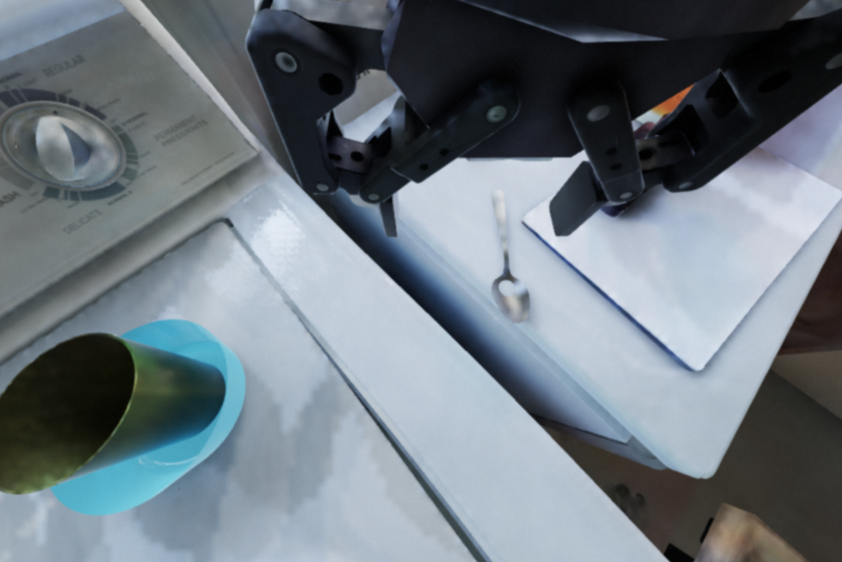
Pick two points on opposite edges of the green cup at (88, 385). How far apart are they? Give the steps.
Real size ≈ 7.9 cm
Edge pixels: (72, 337), (116, 463)
Size in pixels = √((116 - 72)² + (463 - 337)²) = 133 px
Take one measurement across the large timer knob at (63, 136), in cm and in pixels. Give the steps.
Real size ≈ 6.4 cm
Edge pixels: (52, 182), (70, 111)
Size in pixels = √((70 - 52)² + (182 - 111)²) = 73 px
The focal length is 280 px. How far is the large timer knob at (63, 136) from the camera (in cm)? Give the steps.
Distance from the camera = focal length · real size / size in pixels = 280 · 6.4 / 73 = 24.5 cm
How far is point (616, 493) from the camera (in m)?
0.91
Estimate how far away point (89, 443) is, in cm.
18.4
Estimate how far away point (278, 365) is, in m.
0.26
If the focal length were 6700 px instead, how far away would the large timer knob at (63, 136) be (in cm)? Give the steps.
Distance from the camera = focal length · real size / size in pixels = 6700 · 6.4 / 73 = 587.4 cm
